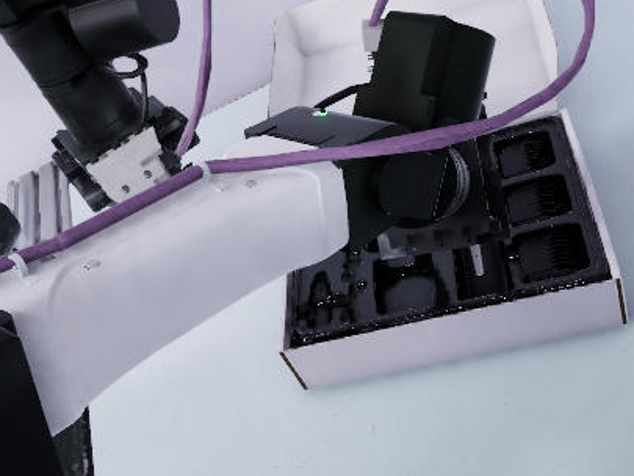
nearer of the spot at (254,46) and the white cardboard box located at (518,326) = white cardboard box located at (518,326)
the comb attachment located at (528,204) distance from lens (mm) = 704
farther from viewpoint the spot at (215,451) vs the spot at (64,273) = spot at (215,451)
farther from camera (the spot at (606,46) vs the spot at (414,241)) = spot at (606,46)
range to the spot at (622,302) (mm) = 626
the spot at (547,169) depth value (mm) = 716
